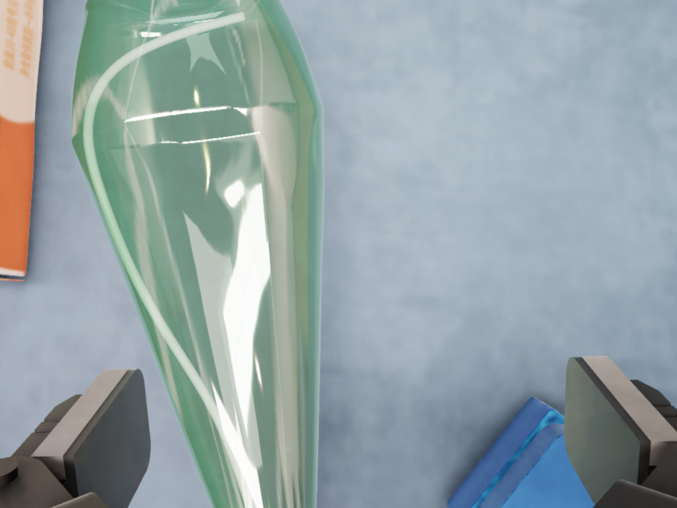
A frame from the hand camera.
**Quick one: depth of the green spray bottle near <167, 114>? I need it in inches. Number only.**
9.7

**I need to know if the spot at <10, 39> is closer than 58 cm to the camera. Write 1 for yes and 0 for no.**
1

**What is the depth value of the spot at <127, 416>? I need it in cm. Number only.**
13.6

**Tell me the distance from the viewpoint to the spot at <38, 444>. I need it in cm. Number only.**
12.2

